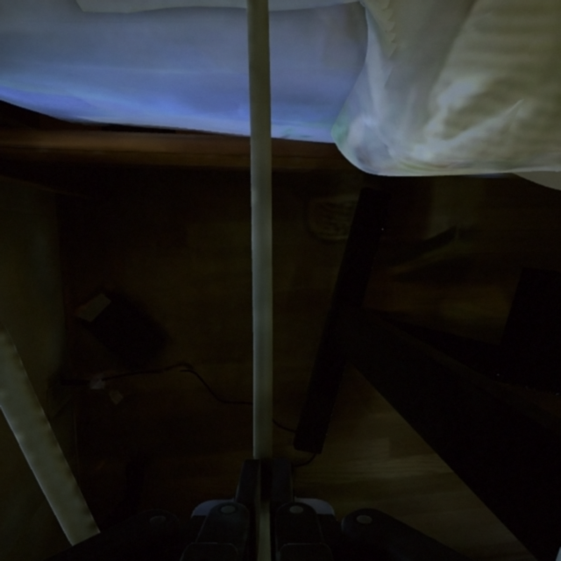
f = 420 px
- pixel (119,276) distance from the black box @ (131,333) (metres): 0.134
- measured depth of pixel (191,3) (metres): 0.229
- more remote of pixel (119,276) and pixel (403,416): pixel (119,276)
